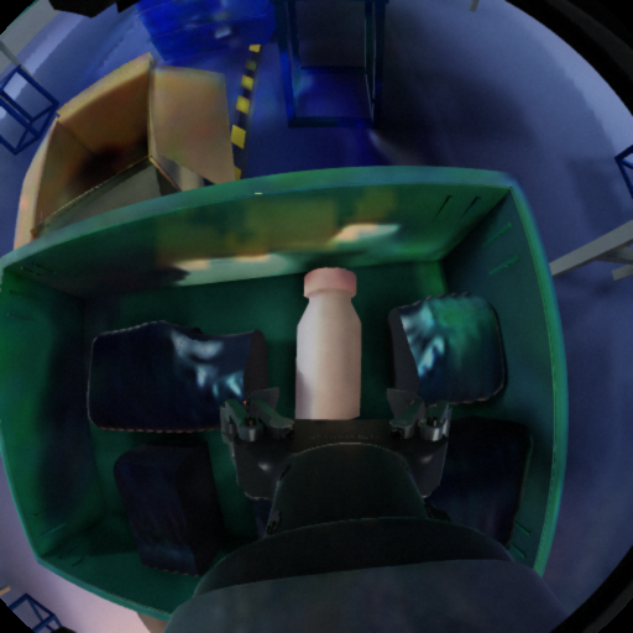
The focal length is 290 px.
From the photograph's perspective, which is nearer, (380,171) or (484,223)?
(380,171)

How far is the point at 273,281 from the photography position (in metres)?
0.371

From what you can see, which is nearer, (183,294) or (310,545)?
(310,545)

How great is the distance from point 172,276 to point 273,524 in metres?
0.346

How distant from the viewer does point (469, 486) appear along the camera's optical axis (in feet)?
0.684

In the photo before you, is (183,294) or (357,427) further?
(183,294)

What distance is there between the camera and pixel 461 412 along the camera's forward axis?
336 mm

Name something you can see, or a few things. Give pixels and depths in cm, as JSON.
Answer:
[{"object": "small bottle", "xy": [328, 340], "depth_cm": 28.4}]

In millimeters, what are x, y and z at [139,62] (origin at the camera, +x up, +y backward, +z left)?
(716, -488, 500)

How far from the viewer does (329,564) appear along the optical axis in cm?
2.9

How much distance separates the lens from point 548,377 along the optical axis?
0.602 ft

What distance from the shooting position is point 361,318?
1.179ft

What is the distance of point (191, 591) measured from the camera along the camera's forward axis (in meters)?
0.194

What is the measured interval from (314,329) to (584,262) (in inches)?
30.82

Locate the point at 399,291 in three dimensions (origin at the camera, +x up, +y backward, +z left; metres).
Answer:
(0.032, -0.362, -0.107)

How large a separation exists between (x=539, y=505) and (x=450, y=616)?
281 millimetres

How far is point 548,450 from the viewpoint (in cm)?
17.4

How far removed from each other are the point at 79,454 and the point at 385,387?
0.468 m
